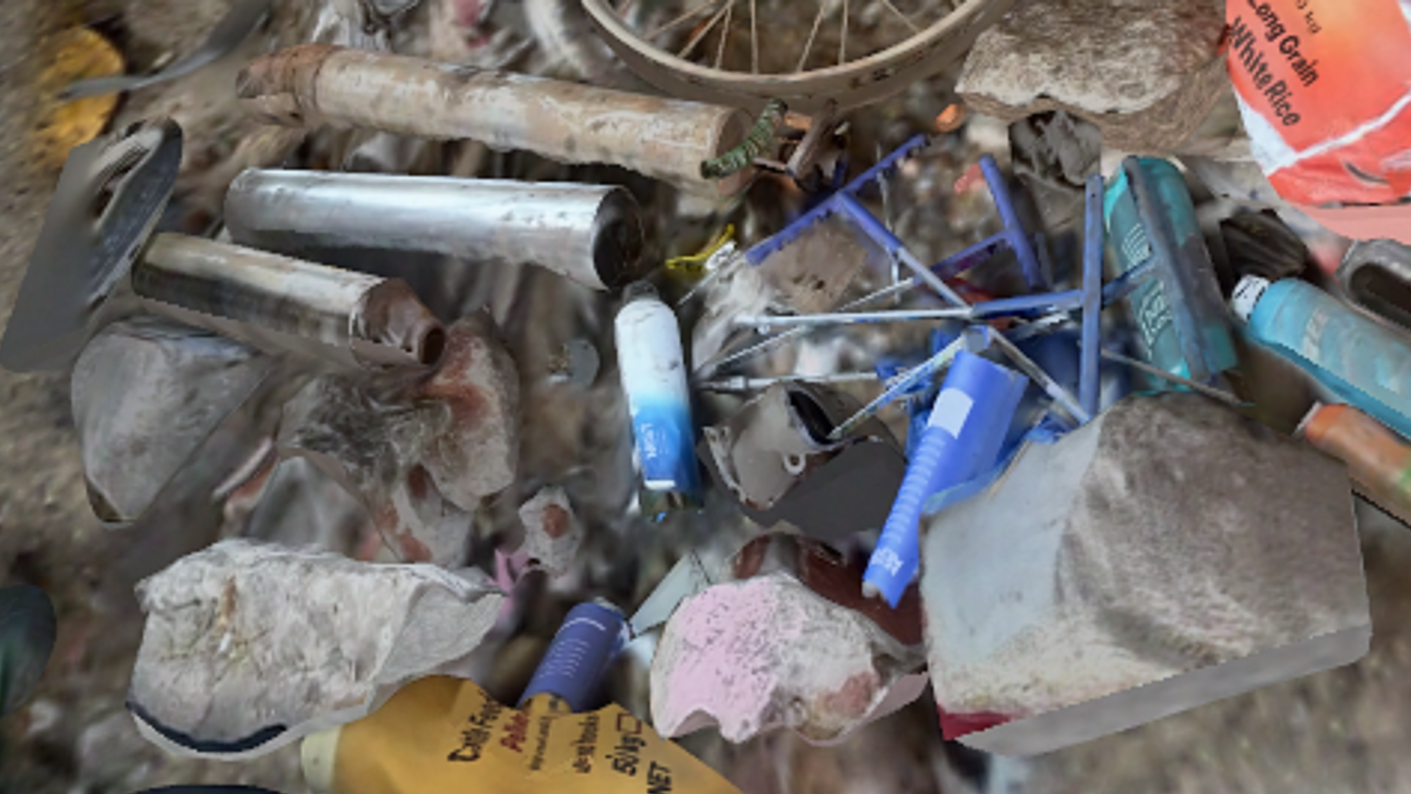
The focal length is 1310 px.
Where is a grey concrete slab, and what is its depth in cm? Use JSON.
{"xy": [1084, 544], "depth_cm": 92.1}
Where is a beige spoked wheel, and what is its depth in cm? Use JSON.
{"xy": [905, 70], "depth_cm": 117.5}
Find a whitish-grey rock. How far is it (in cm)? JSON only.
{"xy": [222, 643], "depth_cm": 109.3}
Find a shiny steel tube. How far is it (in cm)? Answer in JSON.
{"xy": [592, 249], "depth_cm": 117.0}
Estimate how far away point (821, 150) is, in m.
1.155
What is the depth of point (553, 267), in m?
1.172
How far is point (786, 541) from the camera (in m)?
1.035
